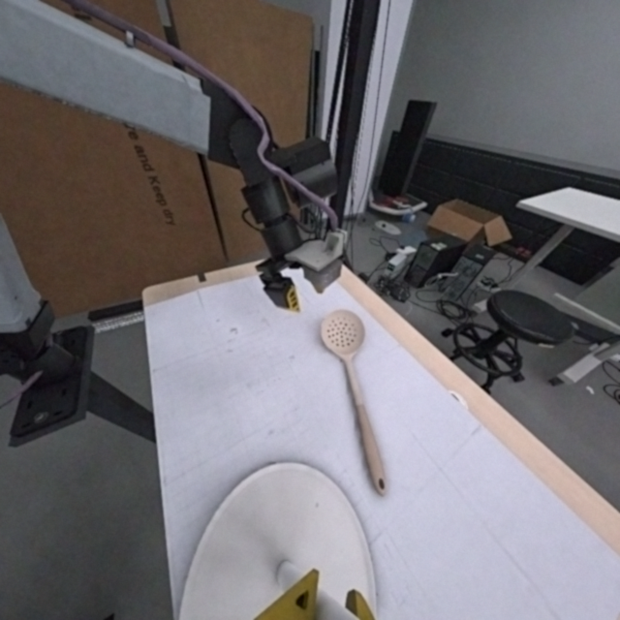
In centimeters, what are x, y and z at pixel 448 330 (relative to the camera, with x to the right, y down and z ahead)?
(89.9, 13.6, 134.7)

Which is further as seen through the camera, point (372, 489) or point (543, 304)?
point (543, 304)

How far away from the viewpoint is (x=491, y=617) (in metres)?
0.241

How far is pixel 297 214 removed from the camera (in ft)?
6.618

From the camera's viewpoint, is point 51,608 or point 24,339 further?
point 51,608

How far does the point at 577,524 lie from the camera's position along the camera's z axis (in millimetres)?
304

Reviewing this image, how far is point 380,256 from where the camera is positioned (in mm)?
2022

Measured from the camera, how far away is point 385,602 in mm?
242

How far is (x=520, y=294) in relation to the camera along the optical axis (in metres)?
0.967

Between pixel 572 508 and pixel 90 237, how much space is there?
6.378 ft

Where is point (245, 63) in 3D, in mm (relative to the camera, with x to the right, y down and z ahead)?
(-356, -1361, 1142)

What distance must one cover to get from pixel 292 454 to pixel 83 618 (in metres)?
0.947

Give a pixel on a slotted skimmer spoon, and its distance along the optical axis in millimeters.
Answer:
[370, 449], 331 millimeters

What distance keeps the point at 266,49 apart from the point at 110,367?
1963 millimetres

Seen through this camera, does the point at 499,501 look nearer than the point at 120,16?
Yes

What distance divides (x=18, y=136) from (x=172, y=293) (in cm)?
103.8

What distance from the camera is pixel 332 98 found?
1002 mm

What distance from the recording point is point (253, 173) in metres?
0.234
